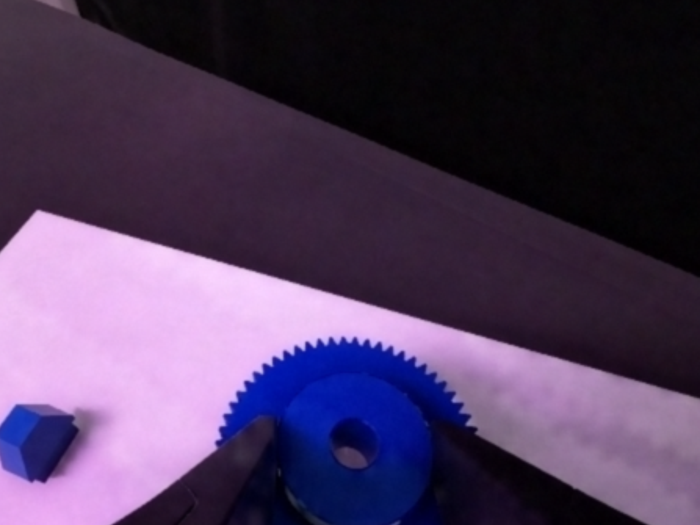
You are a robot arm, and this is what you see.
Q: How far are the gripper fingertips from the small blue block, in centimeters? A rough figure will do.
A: 9 centimetres
